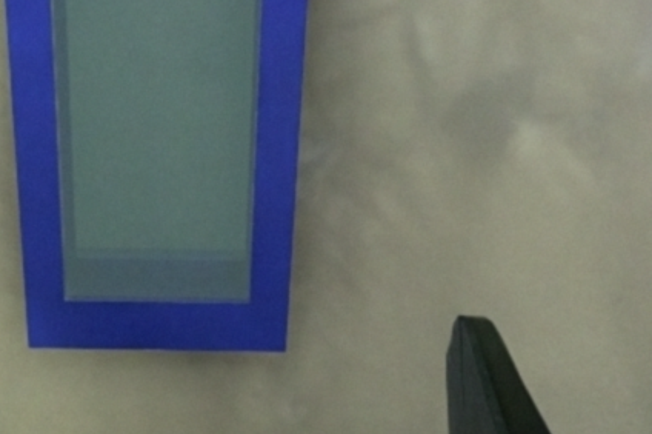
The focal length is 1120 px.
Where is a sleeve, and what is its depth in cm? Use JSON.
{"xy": [157, 154], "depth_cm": 18.2}
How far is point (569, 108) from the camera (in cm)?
20.1
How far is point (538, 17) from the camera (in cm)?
19.3
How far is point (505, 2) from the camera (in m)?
0.19
